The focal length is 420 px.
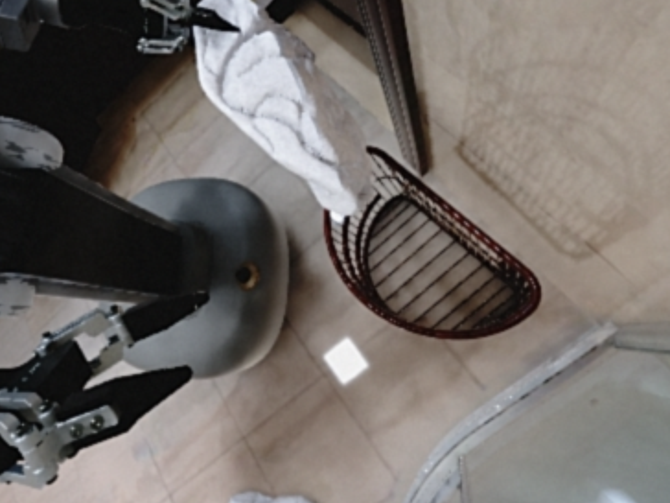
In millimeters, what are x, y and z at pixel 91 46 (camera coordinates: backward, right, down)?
(-1101, -758, -635)

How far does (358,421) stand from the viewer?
1.19 m

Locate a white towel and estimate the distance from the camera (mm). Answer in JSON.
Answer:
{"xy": [277, 91], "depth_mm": 453}

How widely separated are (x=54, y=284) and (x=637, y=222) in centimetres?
78.3

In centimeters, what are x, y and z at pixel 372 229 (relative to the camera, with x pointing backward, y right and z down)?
(-123.7, 8.3, -7.1)

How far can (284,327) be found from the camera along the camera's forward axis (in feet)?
4.15

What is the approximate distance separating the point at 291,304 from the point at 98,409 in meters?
1.10

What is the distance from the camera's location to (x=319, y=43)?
54.11 inches

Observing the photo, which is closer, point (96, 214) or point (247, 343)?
point (96, 214)

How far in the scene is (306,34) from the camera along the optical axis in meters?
1.39

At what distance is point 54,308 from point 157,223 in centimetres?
94.3

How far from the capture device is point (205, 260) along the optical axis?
1037 millimetres

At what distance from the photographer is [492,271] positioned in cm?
116.0

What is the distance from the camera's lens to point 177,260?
0.99 m

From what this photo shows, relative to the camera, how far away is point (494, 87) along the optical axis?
0.57 m

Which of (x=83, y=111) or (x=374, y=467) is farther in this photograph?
(x=83, y=111)

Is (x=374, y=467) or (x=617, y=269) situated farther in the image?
(x=374, y=467)

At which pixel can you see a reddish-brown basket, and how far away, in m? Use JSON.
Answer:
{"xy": [525, 308], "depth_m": 0.761}

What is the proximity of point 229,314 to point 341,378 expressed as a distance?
37.0cm
